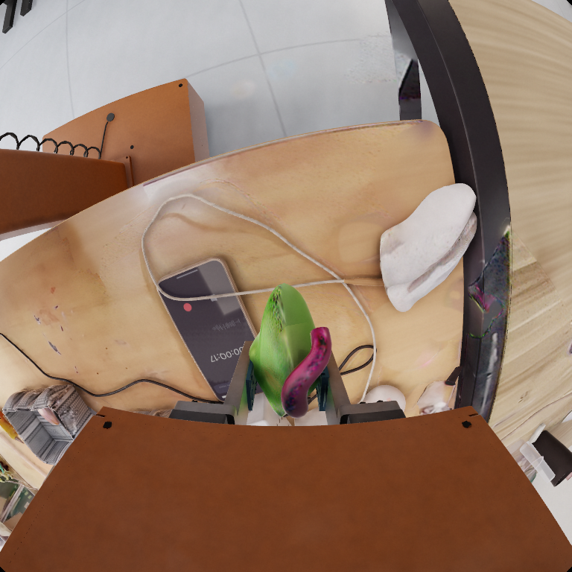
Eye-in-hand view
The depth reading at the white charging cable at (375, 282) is 10.7 inches.
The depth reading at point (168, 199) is 9.1 inches.
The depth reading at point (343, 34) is 29.6 inches.
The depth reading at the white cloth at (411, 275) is 10.3 inches.
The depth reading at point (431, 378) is 12.9 inches.
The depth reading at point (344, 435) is 3.3 inches.
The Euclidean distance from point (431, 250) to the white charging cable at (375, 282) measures 2.7 inches.
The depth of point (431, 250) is 9.9 inches.
